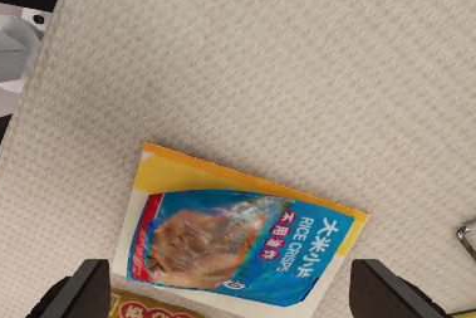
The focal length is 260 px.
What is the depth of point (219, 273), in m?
0.23
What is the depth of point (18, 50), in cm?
54.2
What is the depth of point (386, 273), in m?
0.08
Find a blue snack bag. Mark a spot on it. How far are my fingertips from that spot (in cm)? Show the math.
Where the fingertips would meet: at (228, 271), depth ≈ 9.7 cm
Blue snack bag: at (268, 231), depth ≈ 21.9 cm
Forward = object depth - fingertip depth = 21.9 - 9.7 = 12.2 cm
Right of the fingertips ≈ 4.5 cm
Down from the fingertips ≈ 3.0 cm
Total distance = sqrt(forward^2 + right^2 + down^2) = sqrt(12.2^2 + 4.5^2 + 3.0^2) = 13.3 cm
